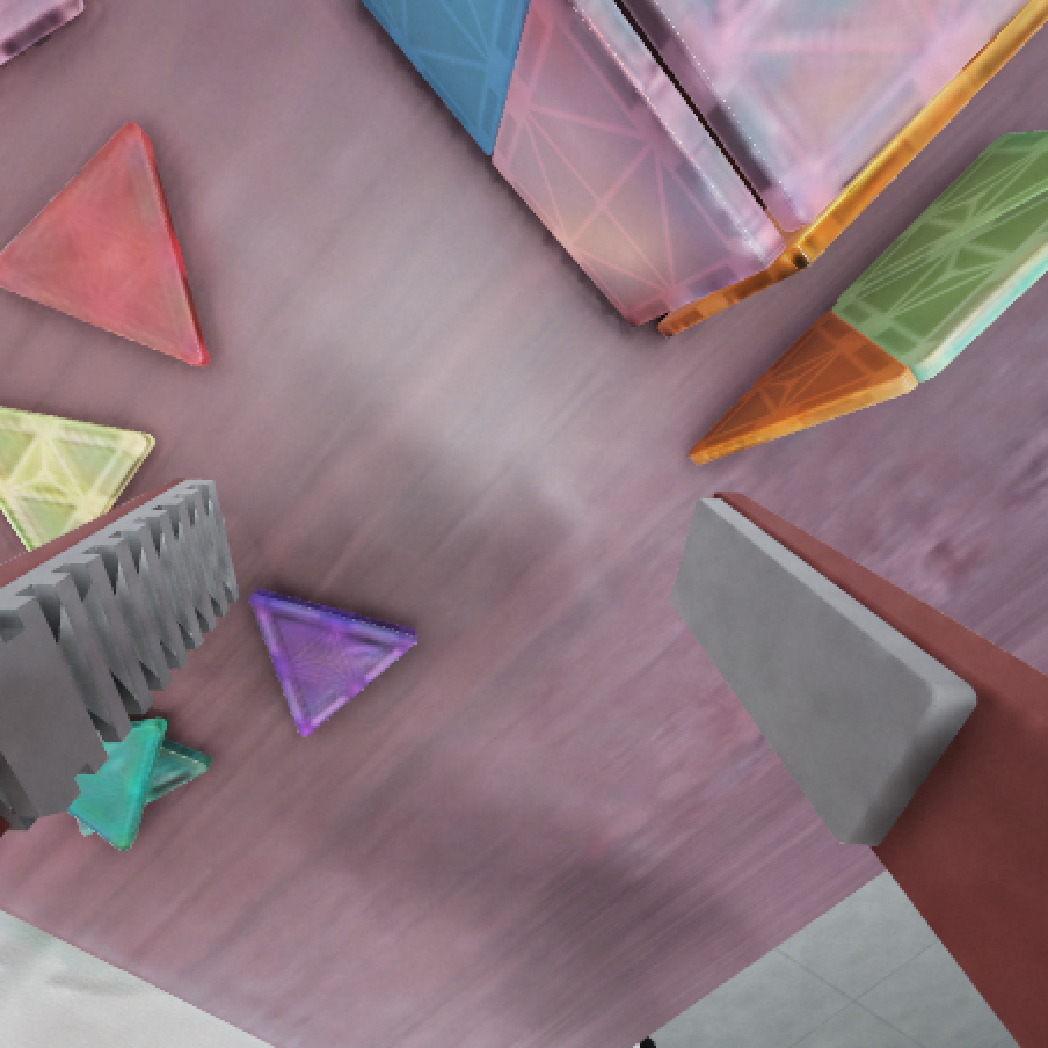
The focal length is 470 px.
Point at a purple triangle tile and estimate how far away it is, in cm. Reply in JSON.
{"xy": [300, 638], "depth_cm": 20.0}
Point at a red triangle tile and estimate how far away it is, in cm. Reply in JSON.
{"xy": [75, 242], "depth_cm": 15.5}
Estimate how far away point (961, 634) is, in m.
0.04
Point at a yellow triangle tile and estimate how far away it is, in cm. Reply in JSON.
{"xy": [98, 462], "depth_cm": 17.5}
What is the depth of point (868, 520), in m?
0.21
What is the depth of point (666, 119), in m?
0.10
